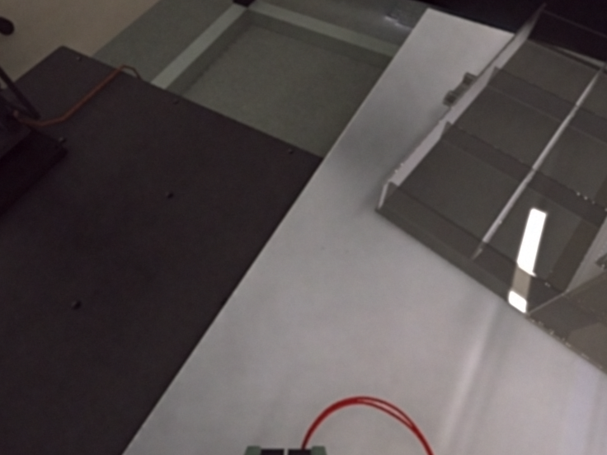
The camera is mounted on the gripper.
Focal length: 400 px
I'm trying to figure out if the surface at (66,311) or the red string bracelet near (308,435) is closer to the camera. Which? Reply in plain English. Of the red string bracelet near (308,435) and the surface at (66,311), the one nearer the lens is the red string bracelet near (308,435).
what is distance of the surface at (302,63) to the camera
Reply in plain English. Measured from the camera, the surface at (302,63) is 1.246 m away.
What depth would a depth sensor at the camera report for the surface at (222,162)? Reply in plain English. The scene depth at the surface at (222,162) is 0.614 m.
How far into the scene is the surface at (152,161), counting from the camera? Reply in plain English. The distance between the lens and the surface at (152,161) is 0.617 m.
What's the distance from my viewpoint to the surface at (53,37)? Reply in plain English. In camera coordinates, the surface at (53,37) has a depth of 1.325 m.
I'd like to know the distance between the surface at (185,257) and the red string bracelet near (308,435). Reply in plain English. The distance of the surface at (185,257) from the red string bracelet near (308,435) is about 0.434 m.
